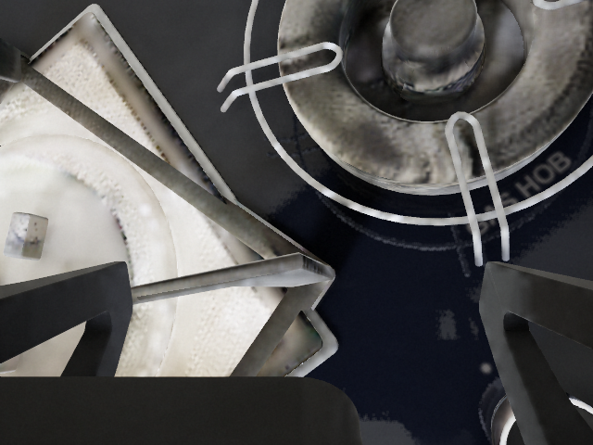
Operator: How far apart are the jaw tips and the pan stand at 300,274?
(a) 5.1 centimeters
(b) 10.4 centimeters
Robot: (a) 5.1 centimeters
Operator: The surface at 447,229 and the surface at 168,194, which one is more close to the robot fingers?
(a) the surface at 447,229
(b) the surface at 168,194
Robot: (a) the surface at 447,229
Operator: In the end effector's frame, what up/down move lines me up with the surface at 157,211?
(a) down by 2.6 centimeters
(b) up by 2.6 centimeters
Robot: (a) down by 2.6 centimeters
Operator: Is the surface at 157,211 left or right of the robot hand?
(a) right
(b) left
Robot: (b) left
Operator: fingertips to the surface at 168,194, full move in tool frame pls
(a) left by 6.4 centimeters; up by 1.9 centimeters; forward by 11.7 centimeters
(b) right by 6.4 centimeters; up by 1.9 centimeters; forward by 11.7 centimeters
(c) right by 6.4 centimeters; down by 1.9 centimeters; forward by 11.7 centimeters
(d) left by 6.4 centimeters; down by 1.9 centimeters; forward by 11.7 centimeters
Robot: (d) left by 6.4 centimeters; down by 1.9 centimeters; forward by 11.7 centimeters
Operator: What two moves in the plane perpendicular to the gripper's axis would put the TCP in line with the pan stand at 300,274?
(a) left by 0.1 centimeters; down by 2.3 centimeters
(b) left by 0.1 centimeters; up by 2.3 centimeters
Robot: (a) left by 0.1 centimeters; down by 2.3 centimeters
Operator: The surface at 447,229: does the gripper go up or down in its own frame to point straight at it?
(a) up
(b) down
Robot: (b) down
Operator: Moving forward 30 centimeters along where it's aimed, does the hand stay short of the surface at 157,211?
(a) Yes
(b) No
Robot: (b) No
